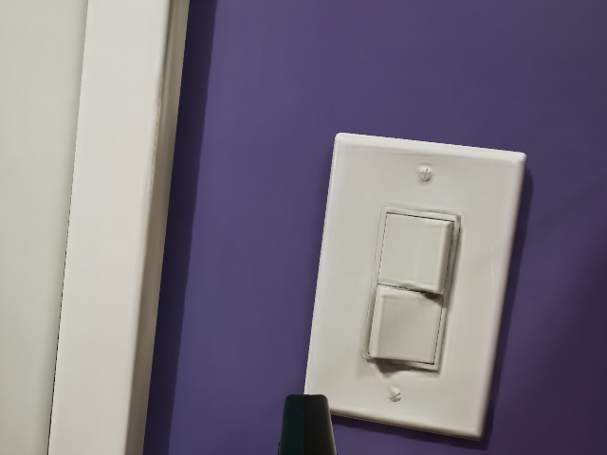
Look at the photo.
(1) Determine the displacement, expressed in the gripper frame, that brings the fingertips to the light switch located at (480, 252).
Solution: 0.073 m right; 0.042 m up; 0.065 m forward
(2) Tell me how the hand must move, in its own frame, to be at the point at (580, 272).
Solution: 0.118 m right; 0.033 m up; 0.069 m forward
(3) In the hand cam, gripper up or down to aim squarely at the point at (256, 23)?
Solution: up
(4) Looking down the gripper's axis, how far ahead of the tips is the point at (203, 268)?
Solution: 0.089 m
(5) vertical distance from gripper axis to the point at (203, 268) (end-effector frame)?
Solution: 0.032 m up
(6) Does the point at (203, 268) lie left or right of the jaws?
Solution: left
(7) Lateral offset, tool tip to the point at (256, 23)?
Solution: 0.022 m left
